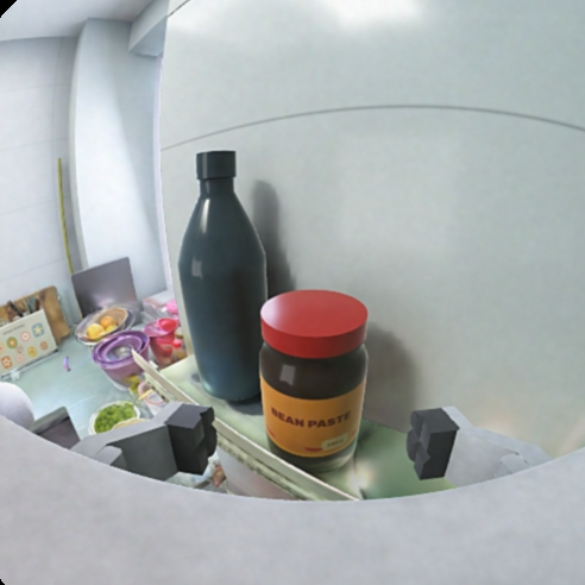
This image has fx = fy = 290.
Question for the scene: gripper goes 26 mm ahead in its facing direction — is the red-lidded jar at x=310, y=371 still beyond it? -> Yes
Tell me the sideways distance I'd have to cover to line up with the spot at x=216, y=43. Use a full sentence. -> The horizontal offset in the image from the tool tip to the spot at x=216, y=43 is 92 mm left.
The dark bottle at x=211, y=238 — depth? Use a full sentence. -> The distance between the lens and the dark bottle at x=211, y=238 is 183 mm.
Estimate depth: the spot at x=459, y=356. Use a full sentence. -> Judging by eye, the spot at x=459, y=356 is 171 mm from the camera.
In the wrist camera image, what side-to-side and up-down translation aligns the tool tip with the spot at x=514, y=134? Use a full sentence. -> The end effector points straight at the spot at x=514, y=134 after shifting 108 mm right and 127 mm up.
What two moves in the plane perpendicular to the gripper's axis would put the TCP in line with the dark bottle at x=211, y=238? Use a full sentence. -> To line the gripper up with the dark bottle at x=211, y=238 in its own frame, it should move 69 mm left and 72 mm up.
